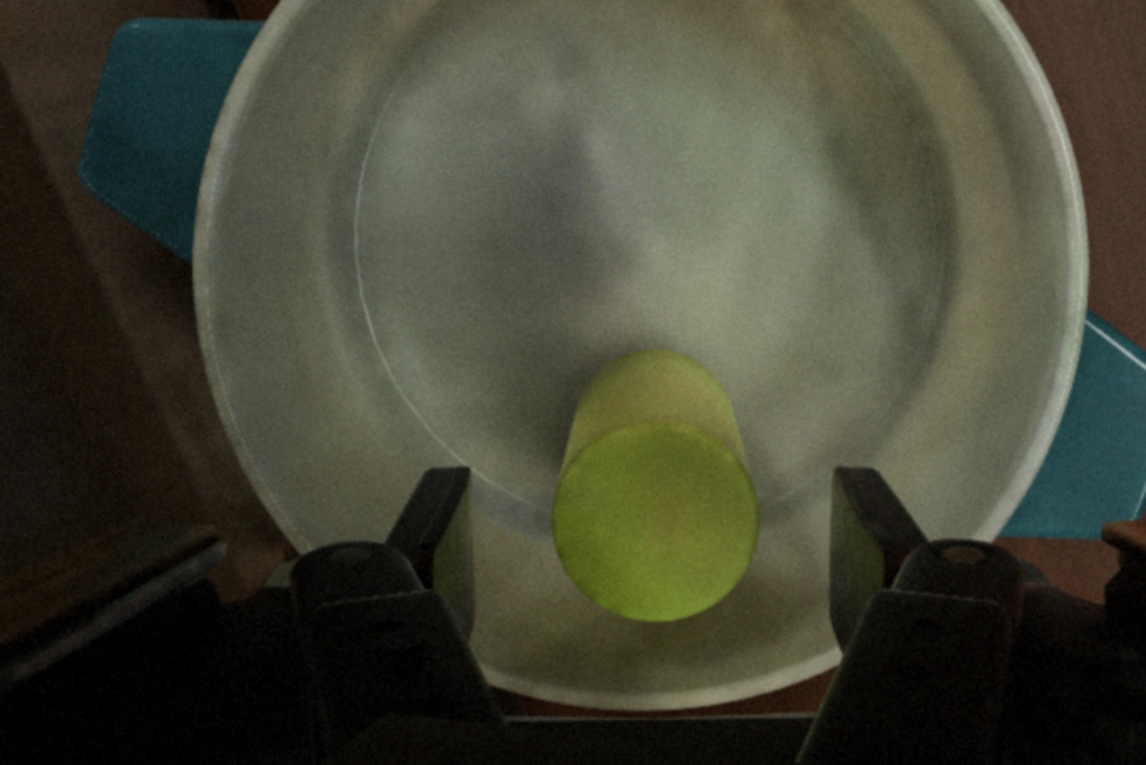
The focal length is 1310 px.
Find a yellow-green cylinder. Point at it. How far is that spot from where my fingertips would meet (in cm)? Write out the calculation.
Where the fingertips would meet: pixel (651, 532), depth: about 18.1 cm
Yellow-green cylinder: pixel (649, 539), depth: about 18.7 cm
Forward = object depth - fingertip depth = 18.7 - 18.1 = 0.6 cm
Right of the fingertips: about 0.0 cm
Down from the fingertips: about 0.2 cm
Distance = sqrt(forward^2 + right^2 + down^2) = sqrt(0.6^2 + 0.0^2 + 0.2^2) = 0.6 cm
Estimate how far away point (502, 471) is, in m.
0.24
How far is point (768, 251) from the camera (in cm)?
23.8
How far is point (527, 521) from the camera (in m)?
0.24
